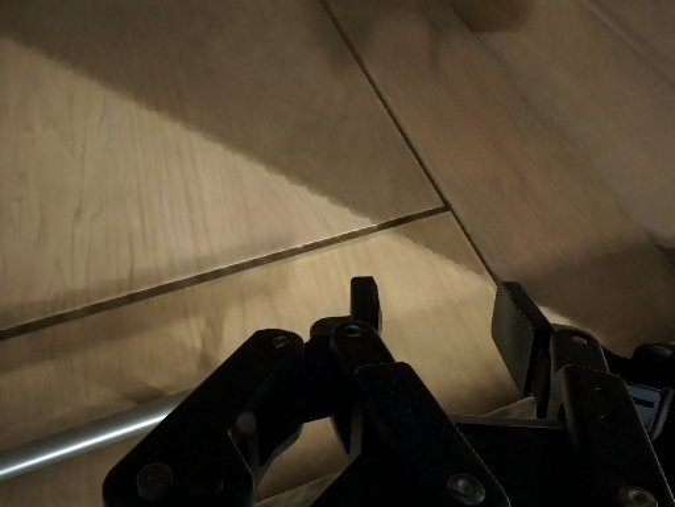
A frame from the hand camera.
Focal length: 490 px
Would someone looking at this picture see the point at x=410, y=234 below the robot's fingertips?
Nope.

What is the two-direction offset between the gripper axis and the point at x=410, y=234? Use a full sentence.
The sideways and vertical offset from the gripper's axis to the point at x=410, y=234 is 0.007 m to the right and 0.012 m down.

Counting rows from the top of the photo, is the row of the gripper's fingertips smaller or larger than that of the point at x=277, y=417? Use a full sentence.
The row number is smaller for the gripper's fingertips.

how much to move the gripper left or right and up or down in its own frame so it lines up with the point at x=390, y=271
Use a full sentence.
The sideways and vertical offset from the gripper's axis to the point at x=390, y=271 is 0.006 m to the left and 0.028 m down.

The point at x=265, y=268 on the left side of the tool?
yep

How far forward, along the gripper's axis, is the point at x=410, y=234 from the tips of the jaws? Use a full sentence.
The remaining forward travel before the fingers are even with the point at x=410, y=234 is 0.119 m.

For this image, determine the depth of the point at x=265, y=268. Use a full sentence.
The point at x=265, y=268 lies at roughly 0.274 m from the camera.

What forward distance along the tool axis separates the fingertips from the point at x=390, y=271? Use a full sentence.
The along-axis distance from the fingertips to the point at x=390, y=271 works out to 0.098 m.

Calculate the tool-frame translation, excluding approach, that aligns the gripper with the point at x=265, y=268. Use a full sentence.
To center the point at x=265, y=268 on the tool axis, the gripper moves 0.076 m to the left and 0.026 m down.

